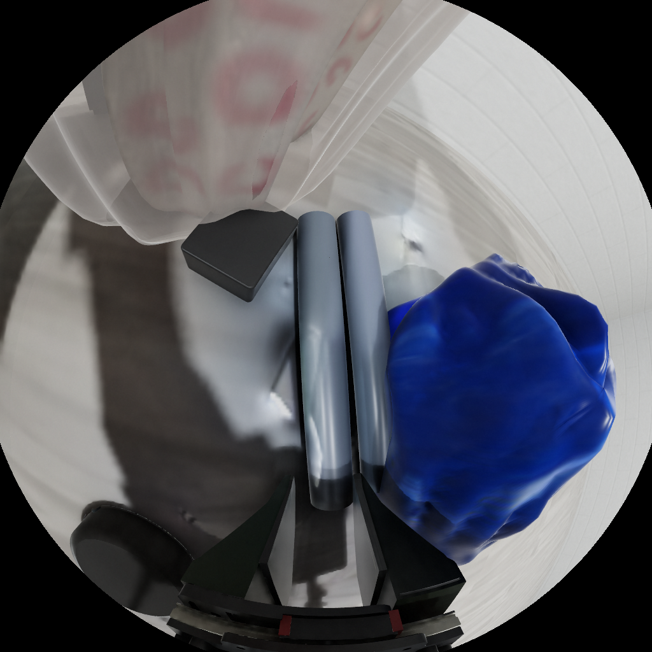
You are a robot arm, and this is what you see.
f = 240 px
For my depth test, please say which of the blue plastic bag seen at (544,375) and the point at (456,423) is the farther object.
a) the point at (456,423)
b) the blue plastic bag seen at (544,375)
a
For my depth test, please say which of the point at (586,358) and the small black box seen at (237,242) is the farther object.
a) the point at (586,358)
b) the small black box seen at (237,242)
b
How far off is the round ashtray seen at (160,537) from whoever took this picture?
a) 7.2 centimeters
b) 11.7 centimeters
a
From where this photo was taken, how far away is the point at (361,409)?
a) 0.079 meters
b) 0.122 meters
b
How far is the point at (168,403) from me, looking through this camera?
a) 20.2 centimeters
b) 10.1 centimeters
b
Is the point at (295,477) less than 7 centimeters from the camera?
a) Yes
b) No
b
